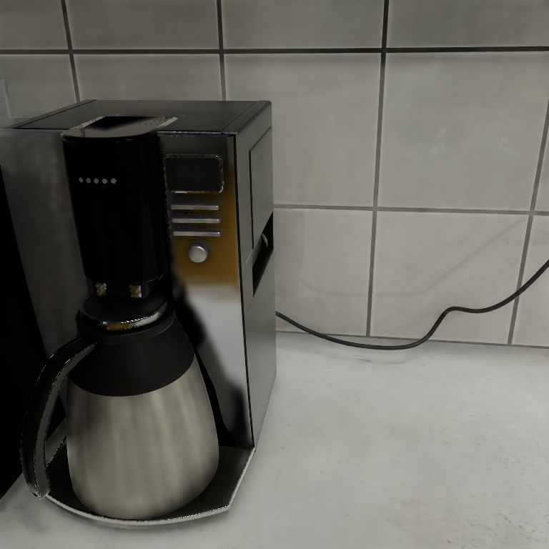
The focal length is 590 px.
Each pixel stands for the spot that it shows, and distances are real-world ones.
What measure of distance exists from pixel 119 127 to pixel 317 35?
32.5cm

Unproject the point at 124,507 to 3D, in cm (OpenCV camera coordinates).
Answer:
(-14.0, 21.8, 54.8)

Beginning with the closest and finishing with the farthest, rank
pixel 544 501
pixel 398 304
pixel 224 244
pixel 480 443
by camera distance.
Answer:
pixel 224 244 < pixel 544 501 < pixel 480 443 < pixel 398 304

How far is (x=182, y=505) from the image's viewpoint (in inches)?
22.35

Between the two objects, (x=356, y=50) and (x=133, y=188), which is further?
(x=356, y=50)

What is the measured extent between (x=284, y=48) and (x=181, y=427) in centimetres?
46.9

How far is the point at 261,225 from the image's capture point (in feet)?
2.00

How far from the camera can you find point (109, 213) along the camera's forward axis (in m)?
0.48

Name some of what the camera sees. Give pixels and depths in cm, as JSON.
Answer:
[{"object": "steel coffee carafe", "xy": [132, 462], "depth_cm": 53.2}, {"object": "power cord", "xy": [448, 310], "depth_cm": 78.1}]

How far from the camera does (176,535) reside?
0.56 meters

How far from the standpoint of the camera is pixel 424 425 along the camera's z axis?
27.32 inches

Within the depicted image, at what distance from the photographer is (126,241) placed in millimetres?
494

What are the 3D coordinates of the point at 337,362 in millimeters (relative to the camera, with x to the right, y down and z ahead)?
(88, 123, 818)

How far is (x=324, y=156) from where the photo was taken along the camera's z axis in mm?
773

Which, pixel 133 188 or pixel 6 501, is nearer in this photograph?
pixel 133 188

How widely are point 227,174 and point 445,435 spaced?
40.6 centimetres

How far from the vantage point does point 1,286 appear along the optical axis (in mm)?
538

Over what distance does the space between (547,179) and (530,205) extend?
3.9 centimetres
